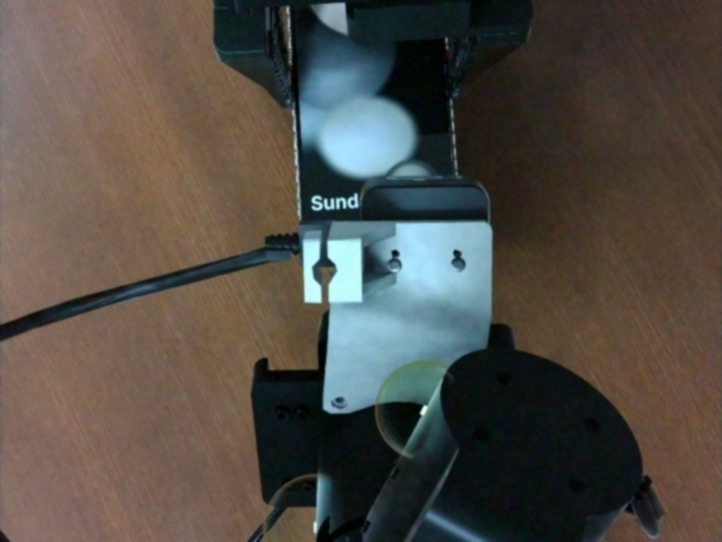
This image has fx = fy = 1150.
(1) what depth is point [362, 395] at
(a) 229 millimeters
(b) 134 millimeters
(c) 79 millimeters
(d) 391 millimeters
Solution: (d)
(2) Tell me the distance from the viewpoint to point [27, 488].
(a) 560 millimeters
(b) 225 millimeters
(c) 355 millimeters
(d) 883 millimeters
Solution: (a)
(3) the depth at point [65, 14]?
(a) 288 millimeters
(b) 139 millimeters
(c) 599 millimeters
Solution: (c)
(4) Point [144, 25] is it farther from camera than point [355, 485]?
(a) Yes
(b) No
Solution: (a)
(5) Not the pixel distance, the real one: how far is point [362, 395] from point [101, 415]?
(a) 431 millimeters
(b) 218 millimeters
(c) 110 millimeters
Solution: (b)
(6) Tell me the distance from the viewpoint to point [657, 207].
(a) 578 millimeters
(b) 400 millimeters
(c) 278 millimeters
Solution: (a)
